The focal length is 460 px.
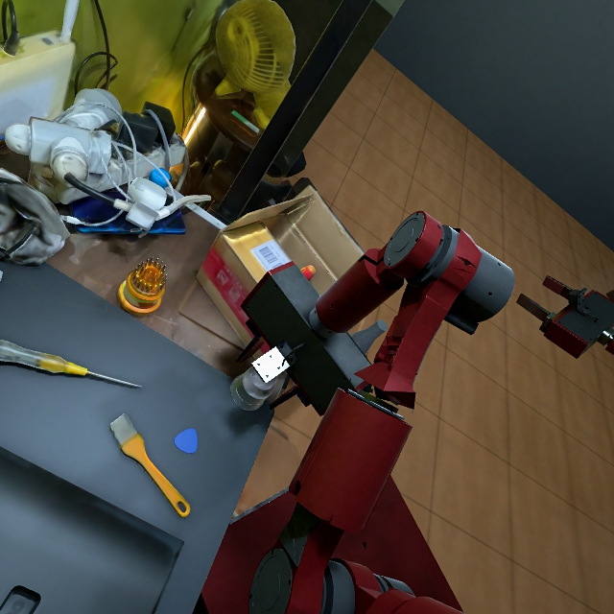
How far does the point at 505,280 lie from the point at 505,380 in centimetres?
207.7

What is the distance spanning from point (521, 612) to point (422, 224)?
1773 millimetres

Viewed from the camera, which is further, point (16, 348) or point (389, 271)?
point (16, 348)

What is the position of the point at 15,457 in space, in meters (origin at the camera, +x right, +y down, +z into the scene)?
(-0.275, 0.142, 0.433)

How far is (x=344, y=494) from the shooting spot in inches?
13.88

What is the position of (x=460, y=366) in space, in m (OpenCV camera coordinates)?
(0.716, 0.279, 2.135)

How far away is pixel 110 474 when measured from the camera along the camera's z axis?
49.0cm

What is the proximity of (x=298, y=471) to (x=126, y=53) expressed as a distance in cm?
97.4

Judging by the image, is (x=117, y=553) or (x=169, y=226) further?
(x=169, y=226)

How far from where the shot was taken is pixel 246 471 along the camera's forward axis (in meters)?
0.57

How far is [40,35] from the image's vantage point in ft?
1.92

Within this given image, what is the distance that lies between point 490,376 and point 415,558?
1333mm

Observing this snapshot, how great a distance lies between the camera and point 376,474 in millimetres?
359

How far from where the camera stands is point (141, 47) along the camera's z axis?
101.9cm

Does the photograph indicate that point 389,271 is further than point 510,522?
No

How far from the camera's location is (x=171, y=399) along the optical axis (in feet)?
1.86

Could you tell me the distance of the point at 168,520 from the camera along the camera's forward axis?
496 mm

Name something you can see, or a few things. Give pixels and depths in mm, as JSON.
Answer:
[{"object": "blue pry pick", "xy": [182, 443], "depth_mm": 545}, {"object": "black charger", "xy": [170, 126], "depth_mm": 716}, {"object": "clear handled yellow screwdriver", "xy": [49, 360], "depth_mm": 500}, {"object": "yellow brush", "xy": [132, 448], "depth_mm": 510}]
